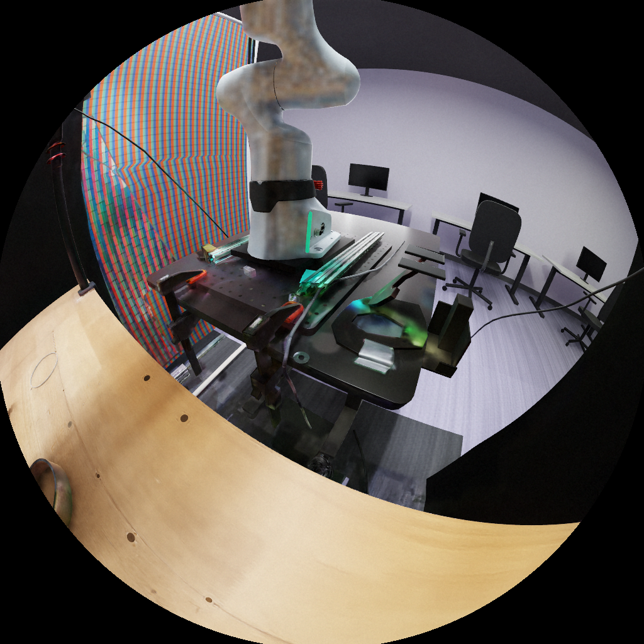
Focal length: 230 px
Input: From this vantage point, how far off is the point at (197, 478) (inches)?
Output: around 5.1 inches
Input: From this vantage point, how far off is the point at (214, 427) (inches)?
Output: around 6.7 inches
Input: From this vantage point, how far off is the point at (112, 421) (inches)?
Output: around 5.8 inches
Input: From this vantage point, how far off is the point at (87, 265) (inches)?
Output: around 18.3 inches
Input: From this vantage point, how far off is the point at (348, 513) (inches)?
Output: around 4.8 inches
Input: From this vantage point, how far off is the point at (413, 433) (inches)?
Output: around 39.5 inches
